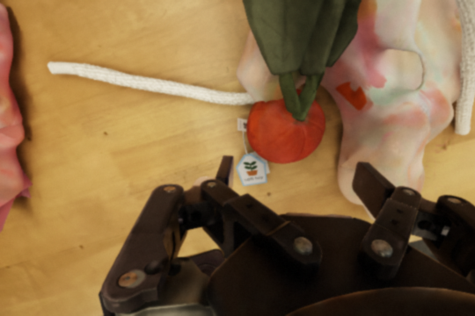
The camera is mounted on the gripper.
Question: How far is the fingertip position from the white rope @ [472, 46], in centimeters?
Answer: The white rope @ [472, 46] lies roughly 17.6 cm from the fingertips.

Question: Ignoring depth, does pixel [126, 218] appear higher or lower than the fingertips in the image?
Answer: In the image, pixel [126, 218] appears lower than the fingertips.

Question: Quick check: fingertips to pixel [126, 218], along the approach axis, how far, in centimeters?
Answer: Pixel [126, 218] lies ahead of the gripper tips, along the gripper axis, by 10.8 cm.

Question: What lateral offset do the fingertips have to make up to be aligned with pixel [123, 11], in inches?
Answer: The TCP must translate sideways to align with pixel [123, 11], by 6.1 in to the left.

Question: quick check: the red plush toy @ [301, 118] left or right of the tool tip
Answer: Horizontally, the red plush toy @ [301, 118] is offset from the gripper to the right.

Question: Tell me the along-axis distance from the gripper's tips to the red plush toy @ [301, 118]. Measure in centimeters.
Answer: The red plush toy @ [301, 118] lies ahead of the gripper tips, along the gripper axis, by 4.9 cm.

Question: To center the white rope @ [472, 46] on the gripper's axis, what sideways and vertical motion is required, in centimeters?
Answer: The in-plane displacement from the gripper axis to the white rope @ [472, 46] amounts to 14.9 cm to the right and 8.1 cm up.

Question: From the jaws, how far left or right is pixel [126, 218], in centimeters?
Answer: The arm's lateral step to align the jaws with pixel [126, 218] is 20.9 cm to the left.

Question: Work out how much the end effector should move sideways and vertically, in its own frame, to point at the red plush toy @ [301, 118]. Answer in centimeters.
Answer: The in-plane displacement from the gripper axis to the red plush toy @ [301, 118] amounts to 1.5 cm to the right and 2.2 cm up.

